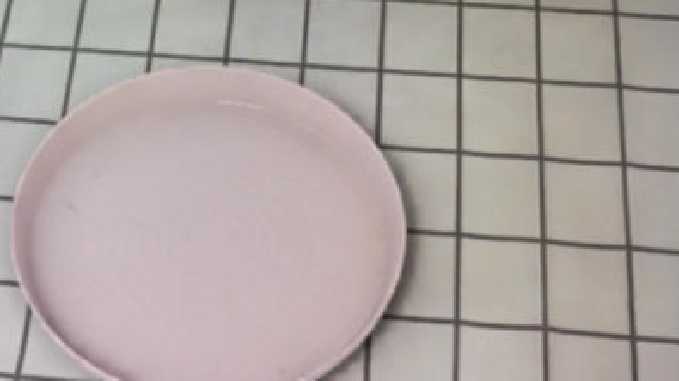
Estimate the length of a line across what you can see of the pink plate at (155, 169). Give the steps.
Actual span ≈ 18.6 cm
Edge pixels: (10, 223), (405, 223)
Span in the image = 405 - 10 = 395 px
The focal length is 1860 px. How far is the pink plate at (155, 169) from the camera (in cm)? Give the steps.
Depth = focal length * actual span / span in the image = 1860 * 18.6 / 395 = 87.6 cm
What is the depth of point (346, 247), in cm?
87.6
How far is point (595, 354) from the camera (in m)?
0.836
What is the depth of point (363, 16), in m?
0.968
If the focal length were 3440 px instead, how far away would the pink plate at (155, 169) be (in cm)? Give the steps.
Depth = focal length * actual span / span in the image = 3440 * 18.6 / 395 = 162.0 cm
